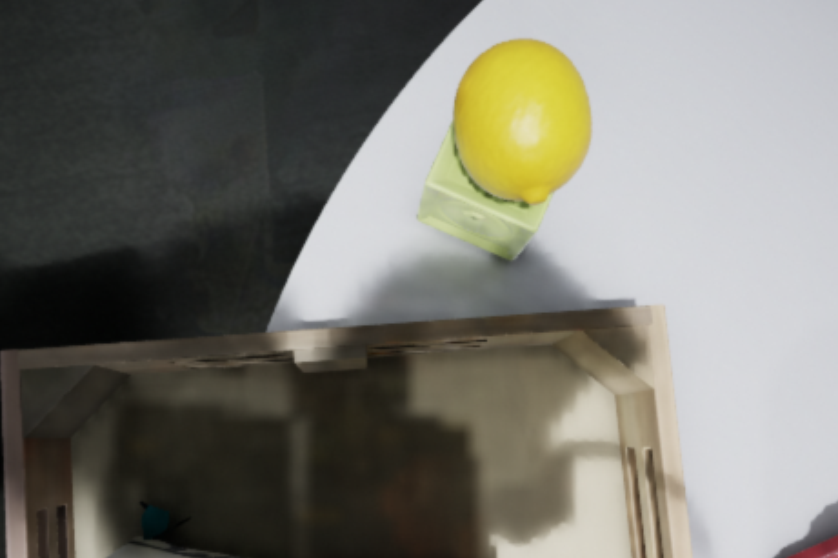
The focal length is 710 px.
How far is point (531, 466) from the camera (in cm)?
34.7
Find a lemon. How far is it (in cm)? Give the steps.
Pixel: (546, 97)
Edge pixels: (522, 38), (522, 201)
Apparent size = 201 - 38 = 163 px
Actual size ≈ 5.9 cm
Distance from the camera = focal length * actual size / apparent size = 710 * 5.9 / 163 = 25.7 cm
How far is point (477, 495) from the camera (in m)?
0.34
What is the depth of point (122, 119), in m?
1.12
